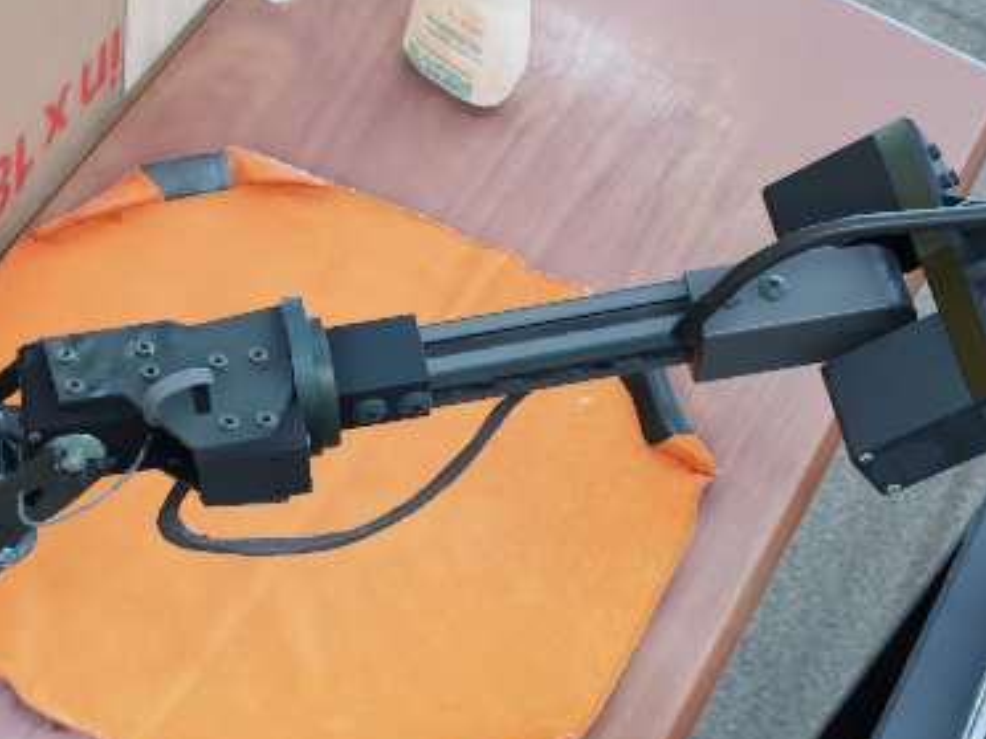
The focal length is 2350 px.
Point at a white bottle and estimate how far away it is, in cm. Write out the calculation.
Pixel: (475, 25)
Opposite edges: (413, 3), (530, 32)
Span in pixels = √((530 - 413)² + (32 - 3)²) = 121 px
Physical span ≈ 5.5 cm
Depth = focal length × physical span / span in pixels = 2350 × 5.5 / 121 = 106.8 cm
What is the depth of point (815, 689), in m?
1.84
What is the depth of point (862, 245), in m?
0.71
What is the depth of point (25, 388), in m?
0.71
